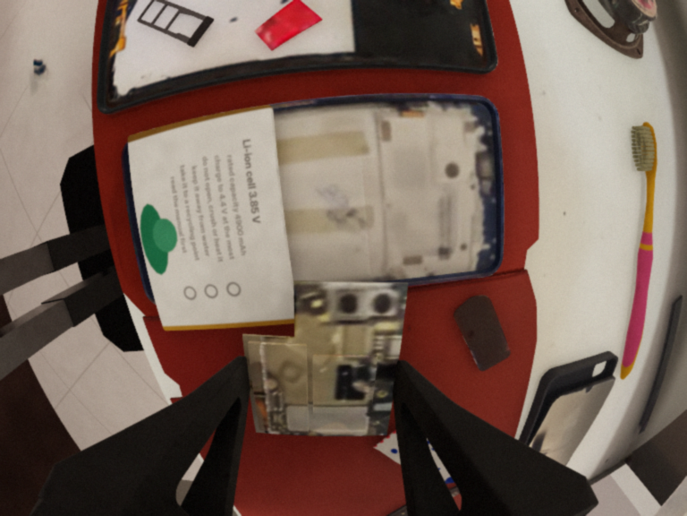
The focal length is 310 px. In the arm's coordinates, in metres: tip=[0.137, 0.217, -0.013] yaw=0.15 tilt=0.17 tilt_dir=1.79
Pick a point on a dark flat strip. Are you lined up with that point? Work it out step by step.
Dark flat strip: at (488, 344)
Where the gripper would land: (323, 329)
Gap right in the image ≈ 0.082 m
Gap up in the image ≈ -0.007 m
Image right, in the arm's axes = (cos(yaw), sin(yaw)) = (cos(0.15), sin(0.15)) = (0.989, 0.149)
Image up, in the arm's axes = (-sin(yaw), cos(yaw)) = (-0.149, 0.989)
Move = gap right × image right + gap up × image up = 0.082 × (0.989, 0.149) + (-0.007) × (-0.149, 0.989) = (0.082, 0.005) m
Goal = tip + move = (0.137, 0.217) + (0.082, 0.005) = (0.219, 0.222) m
Length of the move = √(0.082² + 0.005²) = 0.082 m
Lined up (within 0.02 m)? 0.082 ≥ 0.02, so no
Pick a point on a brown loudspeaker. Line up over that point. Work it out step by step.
Brown loudspeaker: at (586, 19)
Where the gripper would land: (323, 329)
Gap right in the image ≈ 0.135 m
Gap up in the image ≈ 0.176 m
Image right, in the arm's axes = (cos(yaw), sin(yaw)) = (cos(0.15), sin(0.15)) = (0.989, 0.149)
Image up, in the arm's axes = (-sin(yaw), cos(yaw)) = (-0.149, 0.989)
Move = gap right × image right + gap up × image up = 0.135 × (0.989, 0.149) + 0.176 × (-0.149, 0.989) = (0.107, 0.194) m
Goal = tip + move = (0.137, 0.217) + (0.107, 0.194) = (0.244, 0.411) m
Length of the move = √(0.107² + 0.194²) = 0.222 m
Lined up to begin with (within 0.02 m)? 0.222 ≥ 0.02, so no
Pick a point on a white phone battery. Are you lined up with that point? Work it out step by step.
White phone battery: at (194, 254)
Where the gripper would land: (323, 329)
Gap right in the image ≈ -0.052 m
Gap up in the image ≈ 0.036 m
Image right, in the arm's axes = (cos(yaw), sin(yaw)) = (cos(0.15), sin(0.15)) = (0.989, 0.149)
Image up, in the arm's axes = (-sin(yaw), cos(yaw)) = (-0.149, 0.989)
Move = gap right × image right + gap up × image up = -0.052 × (0.989, 0.149) + 0.036 × (-0.149, 0.989) = (-0.057, 0.028) m
Goal = tip + move = (0.137, 0.217) + (-0.057, 0.028) = (0.080, 0.245) m
Length of the move = √((-0.057)² + 0.028²) = 0.064 m
Lined up (within 0.02 m)? 0.064 ≥ 0.02, so no
